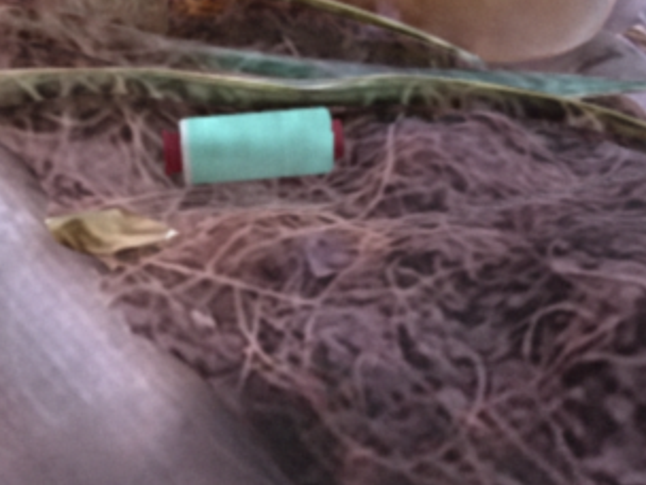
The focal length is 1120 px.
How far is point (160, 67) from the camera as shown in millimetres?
374

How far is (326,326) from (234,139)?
0.247 ft

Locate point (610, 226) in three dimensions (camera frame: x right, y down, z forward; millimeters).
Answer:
(69, -4, 276)

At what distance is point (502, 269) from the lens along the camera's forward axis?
0.283 meters

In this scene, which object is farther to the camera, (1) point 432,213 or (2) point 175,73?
(2) point 175,73

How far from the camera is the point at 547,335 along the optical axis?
0.260 metres

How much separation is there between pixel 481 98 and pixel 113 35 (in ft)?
0.408

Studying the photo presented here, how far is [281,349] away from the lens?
11.06 inches

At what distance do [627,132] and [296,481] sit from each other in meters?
0.187

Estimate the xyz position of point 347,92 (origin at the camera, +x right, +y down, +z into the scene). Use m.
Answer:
(0.008, -0.048, 0.361)

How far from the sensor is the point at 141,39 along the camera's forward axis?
0.380 meters

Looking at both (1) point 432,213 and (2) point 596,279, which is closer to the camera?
(2) point 596,279

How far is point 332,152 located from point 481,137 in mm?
45

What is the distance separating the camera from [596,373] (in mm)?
249

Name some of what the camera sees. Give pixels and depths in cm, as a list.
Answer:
- green thread spool [236, 147]: 33.0 cm

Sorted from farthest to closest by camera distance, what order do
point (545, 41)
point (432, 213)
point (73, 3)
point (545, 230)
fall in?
point (545, 41), point (73, 3), point (432, 213), point (545, 230)

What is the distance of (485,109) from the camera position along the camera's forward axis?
369 mm

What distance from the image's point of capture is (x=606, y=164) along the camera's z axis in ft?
1.136
